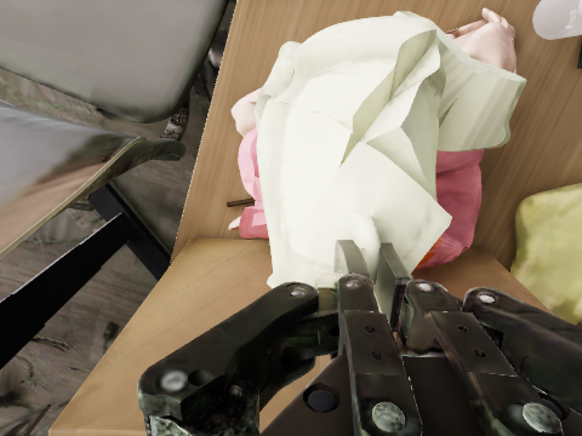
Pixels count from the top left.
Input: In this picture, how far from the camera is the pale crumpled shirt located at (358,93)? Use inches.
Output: About 6.8in.
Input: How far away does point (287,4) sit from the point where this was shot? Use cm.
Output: About 36.1cm.
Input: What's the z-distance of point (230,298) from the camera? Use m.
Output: About 0.322m.
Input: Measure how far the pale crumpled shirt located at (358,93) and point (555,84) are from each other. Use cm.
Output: About 31.4cm.
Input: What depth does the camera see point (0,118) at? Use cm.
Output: About 41.3cm.
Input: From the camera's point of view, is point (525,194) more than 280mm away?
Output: Yep.
